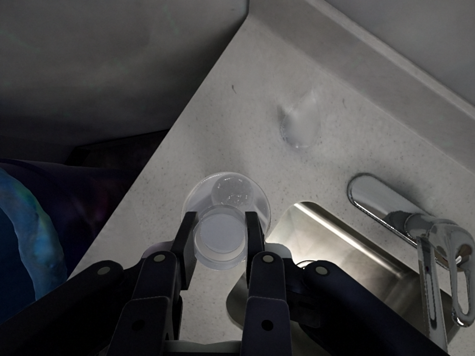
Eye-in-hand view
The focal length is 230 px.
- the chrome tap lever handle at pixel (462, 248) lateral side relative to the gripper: right
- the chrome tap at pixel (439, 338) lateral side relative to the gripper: right
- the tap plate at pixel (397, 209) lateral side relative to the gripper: right
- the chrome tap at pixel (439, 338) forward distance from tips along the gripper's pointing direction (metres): 0.08
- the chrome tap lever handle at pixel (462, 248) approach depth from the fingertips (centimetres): 14
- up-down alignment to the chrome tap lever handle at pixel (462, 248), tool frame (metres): down by 0.12
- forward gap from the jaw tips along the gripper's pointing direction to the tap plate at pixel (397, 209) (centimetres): 23
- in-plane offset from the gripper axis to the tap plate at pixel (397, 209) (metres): right by 0.28 / down by 0.11
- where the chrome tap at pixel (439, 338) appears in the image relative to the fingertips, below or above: below
